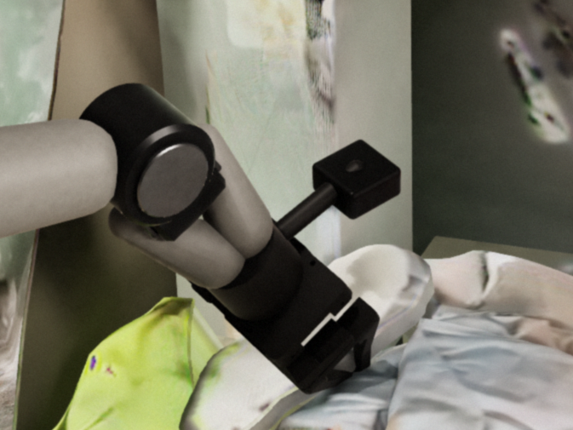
Query: How far does the spot at pixel column 424, row 92 lie from the point of view of this shot?
A. 42.0cm
B. 125.1cm
C. 87.0cm
D. 60.4cm
Result: B
Query: What is the Euclidean distance between the spot at pixel column 498, row 107 and the green cloth rag at pixel column 140, row 413?
A. 83.6cm
B. 180.7cm
C. 38.7cm
Result: C
Query: How far apart are the spot at pixel column 332, row 278 and the spot at pixel column 391, row 74 in real space, point to point?
A. 23.0cm
B. 42.9cm
Result: A
Query: Depth of the spot at pixel column 332, row 278 from the viewer?
A. 100.4cm
B. 203.7cm
Result: A
Query: Need the farther of the spot at pixel column 391, row 74 and the green cloth rag at pixel column 140, row 413 from the camera.
A. the spot at pixel column 391, row 74
B. the green cloth rag at pixel column 140, row 413
Result: A
Query: Give me the direct distance from the spot at pixel column 530, row 371 to the spot at pixel column 5, row 289.
A. 37.6cm
B. 53.4cm
Result: B
Query: which is nearer, the spot at pixel column 5, row 289 or the spot at pixel column 530, row 371
A. the spot at pixel column 530, row 371
B. the spot at pixel column 5, row 289
Result: A
Query: Need depth of the spot at pixel column 498, row 107 from the camera.
A. 233.1cm
B. 123.1cm
Result: B
